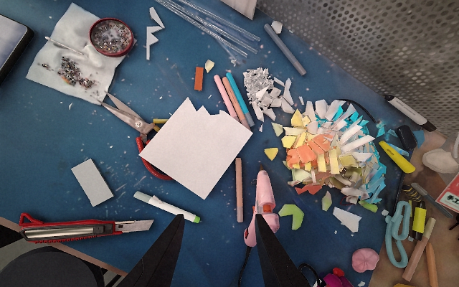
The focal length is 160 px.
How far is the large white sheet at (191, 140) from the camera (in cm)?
28.8
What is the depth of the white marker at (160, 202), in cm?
28.1
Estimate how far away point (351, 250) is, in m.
0.355
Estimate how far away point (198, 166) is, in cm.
28.8
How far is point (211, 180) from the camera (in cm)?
28.6
